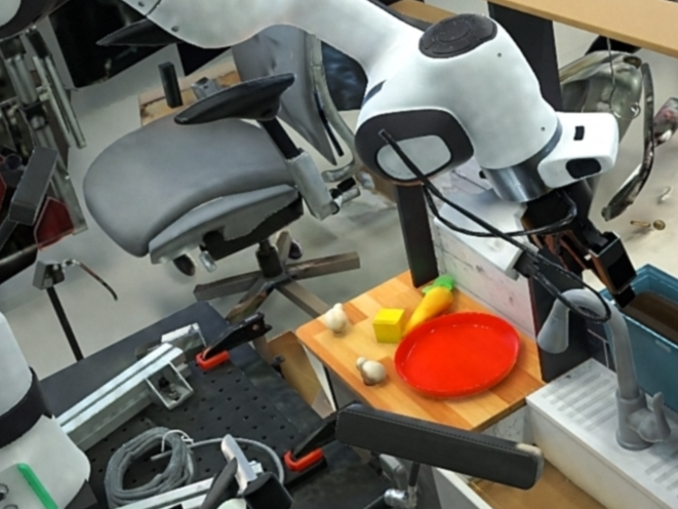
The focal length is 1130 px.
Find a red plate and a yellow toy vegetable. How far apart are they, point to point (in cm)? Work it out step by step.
Red plate: at (434, 360), depth ≈ 163.3 cm
Yellow toy vegetable: at (431, 306), depth ≈ 170.6 cm
Offset across the image ≈ 7.2 cm
Depth offset = 170.6 − 163.3 = 7.3 cm
Straight-line distance = √(offset across the image² + depth offset²) = √(7.2² + 7.3²) = 10.3 cm
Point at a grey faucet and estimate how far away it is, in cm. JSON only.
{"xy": [620, 346], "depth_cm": 133.0}
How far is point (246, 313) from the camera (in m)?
2.720
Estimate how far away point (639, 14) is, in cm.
112.8
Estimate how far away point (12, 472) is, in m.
1.188
